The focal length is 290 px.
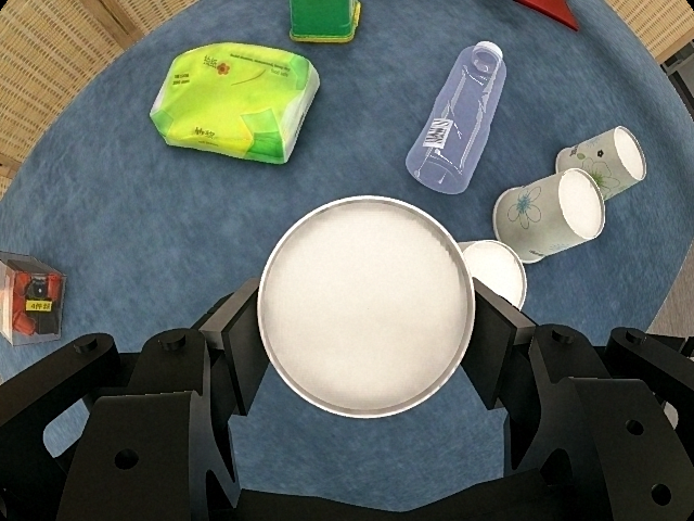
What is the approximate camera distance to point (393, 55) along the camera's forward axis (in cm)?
26.2

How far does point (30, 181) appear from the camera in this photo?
254 millimetres

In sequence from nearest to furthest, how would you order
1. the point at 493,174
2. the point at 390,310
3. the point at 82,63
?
the point at 390,310 → the point at 493,174 → the point at 82,63

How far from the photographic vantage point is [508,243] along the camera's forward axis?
23.5cm

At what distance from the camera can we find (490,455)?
0.744 feet

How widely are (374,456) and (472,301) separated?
234 millimetres

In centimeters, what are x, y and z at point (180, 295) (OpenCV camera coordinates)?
(-15.4, 3.3, 24.1)

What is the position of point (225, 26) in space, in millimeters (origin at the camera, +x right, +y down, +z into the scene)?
(-155, -297, 269)

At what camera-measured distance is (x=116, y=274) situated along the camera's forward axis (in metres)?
0.24

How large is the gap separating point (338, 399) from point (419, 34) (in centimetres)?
36.8

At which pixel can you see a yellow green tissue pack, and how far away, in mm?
[240, 114], 214 mm

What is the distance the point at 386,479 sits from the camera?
22.6 cm

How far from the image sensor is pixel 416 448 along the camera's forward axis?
229mm

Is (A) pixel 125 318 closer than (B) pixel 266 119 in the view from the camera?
No

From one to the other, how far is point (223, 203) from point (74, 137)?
29.4 centimetres

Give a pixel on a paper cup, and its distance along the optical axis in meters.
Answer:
[552, 212], 0.171 meters

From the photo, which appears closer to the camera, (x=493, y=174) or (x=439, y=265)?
(x=439, y=265)

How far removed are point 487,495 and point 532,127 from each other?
347mm

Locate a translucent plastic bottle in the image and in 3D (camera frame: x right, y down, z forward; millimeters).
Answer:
[473, 79], at (108, -155, 203)

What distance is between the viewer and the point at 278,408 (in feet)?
0.76
